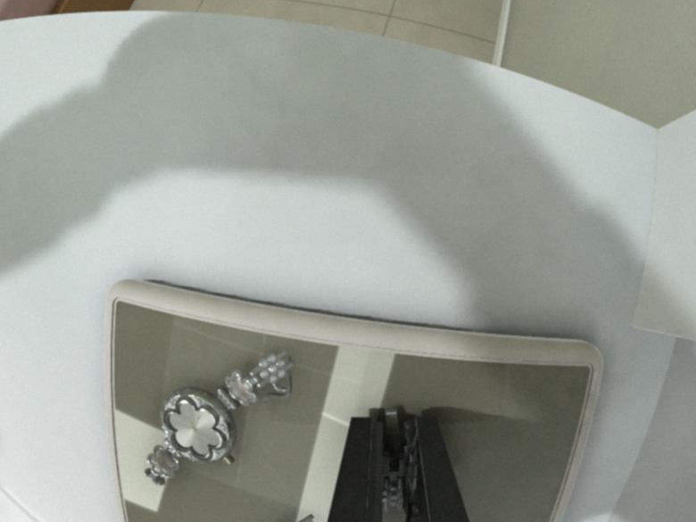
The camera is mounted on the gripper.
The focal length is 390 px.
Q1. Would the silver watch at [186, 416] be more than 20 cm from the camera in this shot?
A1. nope

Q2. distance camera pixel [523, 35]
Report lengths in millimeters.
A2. It's roughly 642 mm from the lens.

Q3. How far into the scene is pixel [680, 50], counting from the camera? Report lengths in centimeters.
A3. It's about 16.8 cm away.

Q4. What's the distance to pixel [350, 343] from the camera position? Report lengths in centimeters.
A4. Pixel [350, 343] sits about 12.2 cm away.

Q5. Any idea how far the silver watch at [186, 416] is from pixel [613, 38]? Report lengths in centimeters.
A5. Just about 43.5 cm.

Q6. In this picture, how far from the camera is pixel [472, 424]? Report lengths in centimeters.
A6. About 11.8 cm.

